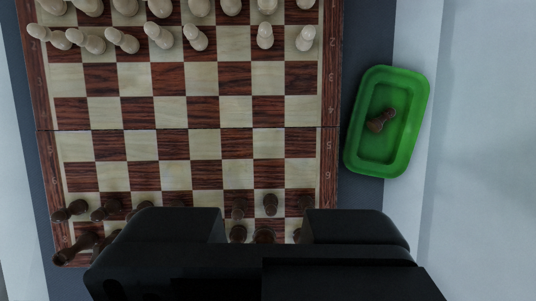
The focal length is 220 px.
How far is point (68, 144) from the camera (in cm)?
20.7
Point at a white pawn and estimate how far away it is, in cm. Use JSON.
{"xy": [119, 38], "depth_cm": 17.2}
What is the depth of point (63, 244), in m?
0.22
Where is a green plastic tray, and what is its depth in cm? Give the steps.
Pixel: (392, 82)
Opposite edges: (371, 176), (399, 67)
Span in pixels = √((399 - 371)² + (176 - 67)²) = 113 px
Physical span ≈ 11.3 cm
Depth = focal length × physical span / span in pixels = 220 × 11.3 / 113 = 22.0 cm
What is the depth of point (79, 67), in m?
0.20
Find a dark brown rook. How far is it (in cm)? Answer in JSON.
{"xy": [90, 235], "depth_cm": 21.3}
